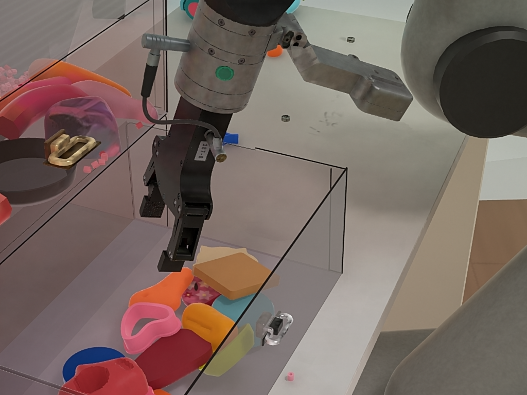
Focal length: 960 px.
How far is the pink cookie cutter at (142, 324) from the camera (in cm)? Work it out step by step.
True span: about 4.6 cm
Edges: (122, 336), (172, 308)
Span in the image = sqrt((172 - 122)^2 + (336 - 308)^2) = 57 px
Depth = focal length * true span / span in the image = 960 * 4.6 / 57 = 77.5 cm
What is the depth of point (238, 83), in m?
0.674
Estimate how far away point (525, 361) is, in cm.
102.6
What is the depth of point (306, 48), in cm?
69.0
